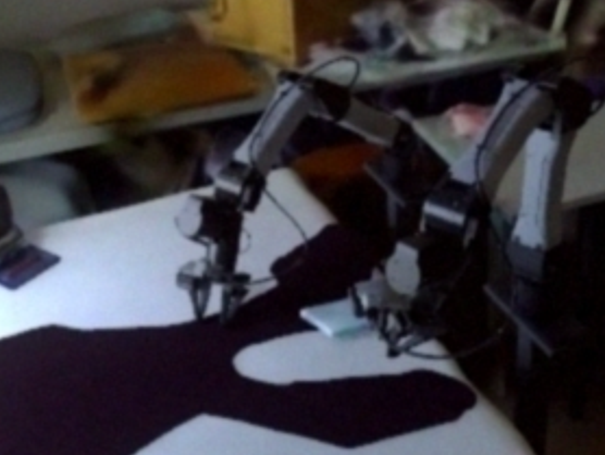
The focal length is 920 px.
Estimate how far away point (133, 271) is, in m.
1.88
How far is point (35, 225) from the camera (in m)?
2.44
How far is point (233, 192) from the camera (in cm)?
162.7
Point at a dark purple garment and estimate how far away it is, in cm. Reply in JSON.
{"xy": [83, 429], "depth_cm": 148.8}
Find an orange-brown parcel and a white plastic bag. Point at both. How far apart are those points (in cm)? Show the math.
Orange-brown parcel: pixel (114, 88), depth ≈ 255.6 cm
White plastic bag: pixel (429, 14), depth ≈ 261.6 cm
Gap in the image plane ≈ 91.6 cm
Depth gap = 261.6 - 255.6 = 6.0 cm
Total distance = sqrt(gap in the image plane^2 + depth gap^2) = sqrt(91.6^2 + 6.0^2) = 91.8 cm
